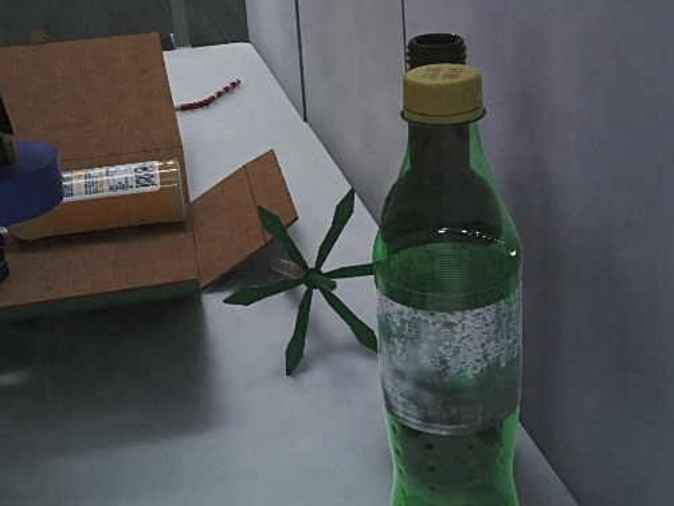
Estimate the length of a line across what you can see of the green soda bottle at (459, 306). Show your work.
Actual size: about 6.0 cm
Opposite edges: (376, 306), (522, 306)
Apparent size = 522 - 376 = 146 px
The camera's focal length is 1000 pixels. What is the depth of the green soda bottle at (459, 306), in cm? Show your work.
Distance = focal length * actual size / apparent size = 1000 * 6.0 / 146 = 41.1 cm
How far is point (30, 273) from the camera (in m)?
0.780
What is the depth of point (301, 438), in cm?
57.2
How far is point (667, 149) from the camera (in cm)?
38.4
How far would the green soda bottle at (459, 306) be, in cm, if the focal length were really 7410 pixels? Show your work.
Distance = focal length * actual size / apparent size = 7410 * 6.0 / 146 = 304.5 cm
